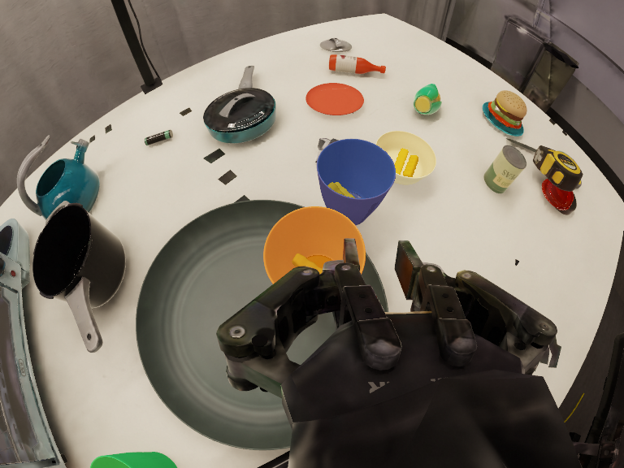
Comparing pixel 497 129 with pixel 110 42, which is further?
pixel 110 42

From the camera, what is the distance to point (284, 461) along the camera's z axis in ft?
0.585

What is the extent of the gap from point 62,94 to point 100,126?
45.3cm

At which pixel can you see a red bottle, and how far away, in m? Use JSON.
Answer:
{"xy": [341, 60], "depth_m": 0.441}

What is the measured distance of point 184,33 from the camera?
2.366ft

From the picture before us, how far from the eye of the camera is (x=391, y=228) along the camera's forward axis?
0.314 m

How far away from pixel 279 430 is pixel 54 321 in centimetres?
34.6

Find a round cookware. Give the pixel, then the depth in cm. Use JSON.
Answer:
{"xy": [261, 103], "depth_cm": 36.9}

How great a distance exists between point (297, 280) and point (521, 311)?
9.9 centimetres

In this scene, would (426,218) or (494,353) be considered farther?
(426,218)

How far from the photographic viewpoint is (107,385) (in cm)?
22.4

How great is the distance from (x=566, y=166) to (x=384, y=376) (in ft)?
1.509

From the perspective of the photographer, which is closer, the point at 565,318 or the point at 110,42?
the point at 565,318

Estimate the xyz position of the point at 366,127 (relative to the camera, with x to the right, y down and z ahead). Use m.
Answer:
(0.083, -0.164, 0.392)

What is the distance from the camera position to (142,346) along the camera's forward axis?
22.0cm

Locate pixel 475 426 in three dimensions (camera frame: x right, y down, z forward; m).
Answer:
(0.025, 0.030, 0.029)

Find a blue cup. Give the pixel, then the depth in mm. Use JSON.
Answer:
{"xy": [357, 162], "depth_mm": 297}

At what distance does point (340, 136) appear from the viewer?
383 mm

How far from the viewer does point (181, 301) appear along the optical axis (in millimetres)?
267

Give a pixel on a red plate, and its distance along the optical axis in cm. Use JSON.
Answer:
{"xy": [340, 94], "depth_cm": 42.3}

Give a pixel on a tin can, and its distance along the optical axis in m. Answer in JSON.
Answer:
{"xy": [507, 171], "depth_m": 0.300}

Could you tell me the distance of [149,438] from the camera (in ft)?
0.662

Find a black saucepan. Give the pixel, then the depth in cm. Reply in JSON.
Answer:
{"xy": [90, 280], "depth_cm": 22.4}
